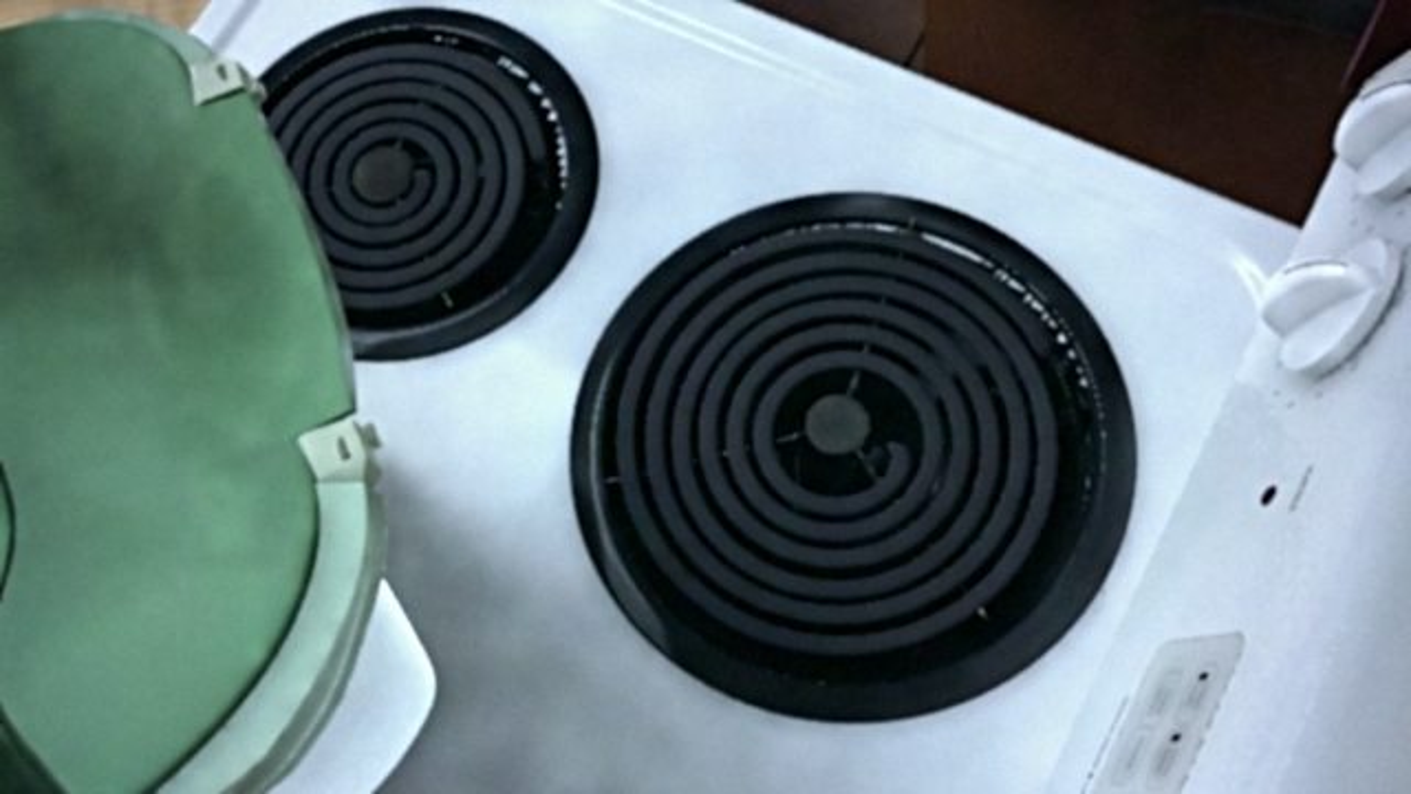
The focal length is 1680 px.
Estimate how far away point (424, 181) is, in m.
0.798
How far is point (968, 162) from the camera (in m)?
0.789
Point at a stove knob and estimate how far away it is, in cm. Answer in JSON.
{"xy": [1295, 298], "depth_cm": 54.1}
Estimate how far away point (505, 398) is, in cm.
76.3
